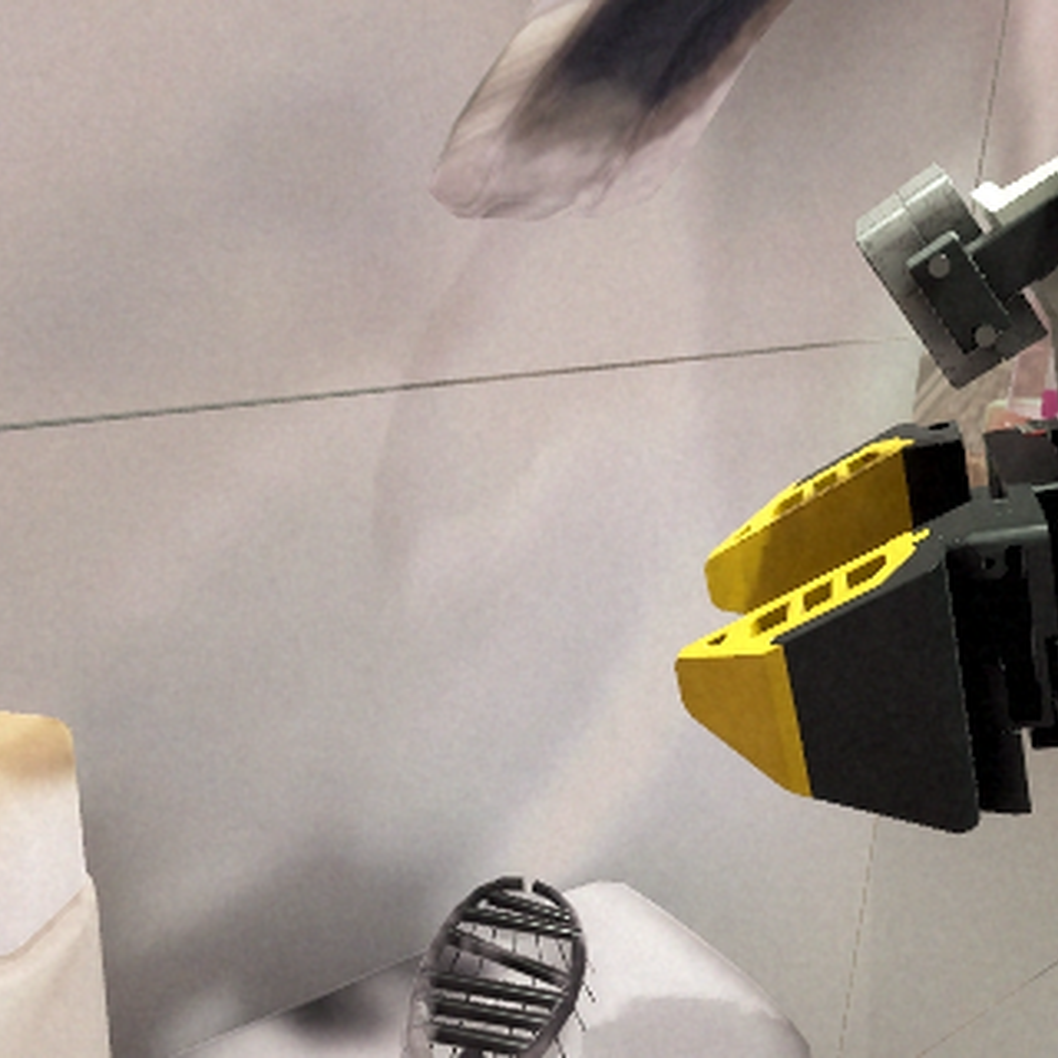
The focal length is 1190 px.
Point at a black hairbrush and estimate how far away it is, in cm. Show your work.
Location: (570, 924)
Edge pixels: (419, 967), (588, 967)
Size in pixels = 588 - 419 = 169 px
True size ≈ 5.9 cm
Distance from the camera = focal length * true size / size in pixels = 1190 * 5.9 / 169 = 41.5 cm
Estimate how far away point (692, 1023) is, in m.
0.434
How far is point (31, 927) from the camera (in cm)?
27.8
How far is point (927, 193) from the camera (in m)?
0.248
